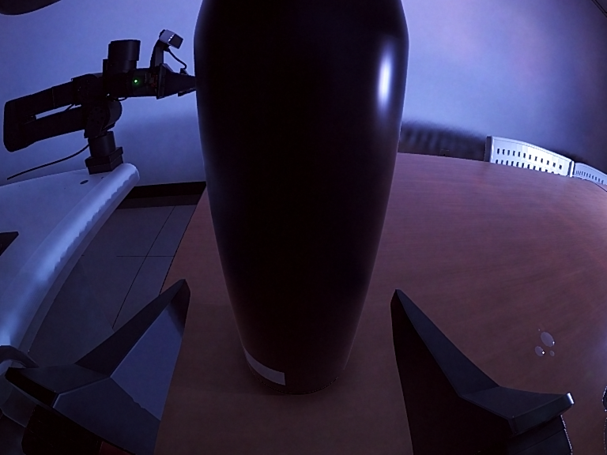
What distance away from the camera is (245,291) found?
90 mm

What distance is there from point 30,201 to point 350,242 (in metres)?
0.615

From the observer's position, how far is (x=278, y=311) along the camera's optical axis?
89 millimetres

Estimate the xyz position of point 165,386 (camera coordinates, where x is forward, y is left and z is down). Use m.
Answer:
(0.082, 0.054, 0.063)

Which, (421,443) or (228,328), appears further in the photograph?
(228,328)

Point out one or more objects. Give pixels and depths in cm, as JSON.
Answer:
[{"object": "black insulated cup", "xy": [329, 94], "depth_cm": 5.1}]

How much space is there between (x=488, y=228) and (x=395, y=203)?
13.2 cm

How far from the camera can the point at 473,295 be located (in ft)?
0.648

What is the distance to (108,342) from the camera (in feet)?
0.216

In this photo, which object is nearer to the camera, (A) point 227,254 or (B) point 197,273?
(A) point 227,254

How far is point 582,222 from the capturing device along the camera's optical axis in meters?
0.327

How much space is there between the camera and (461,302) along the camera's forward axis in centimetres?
19.1

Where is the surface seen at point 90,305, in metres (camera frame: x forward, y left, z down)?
(0.447, 0.477, 0.174)

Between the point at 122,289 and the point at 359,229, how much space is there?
1430mm

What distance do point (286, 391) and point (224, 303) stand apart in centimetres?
8.5

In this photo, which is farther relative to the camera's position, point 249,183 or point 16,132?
point 16,132

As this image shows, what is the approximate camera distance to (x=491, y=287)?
20.3 cm

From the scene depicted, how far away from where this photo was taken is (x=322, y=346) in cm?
10.4
